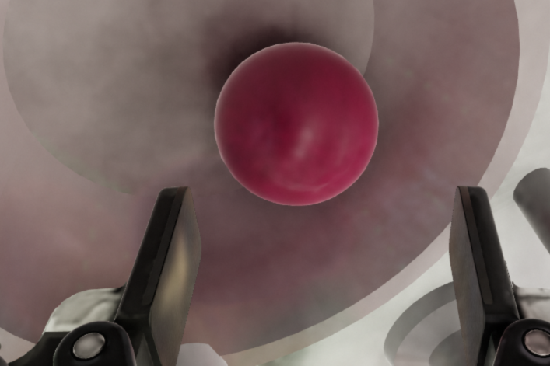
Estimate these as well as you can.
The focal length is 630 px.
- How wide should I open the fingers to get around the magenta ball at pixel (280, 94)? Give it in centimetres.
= 4.7
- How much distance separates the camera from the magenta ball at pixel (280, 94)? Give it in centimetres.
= 17.0
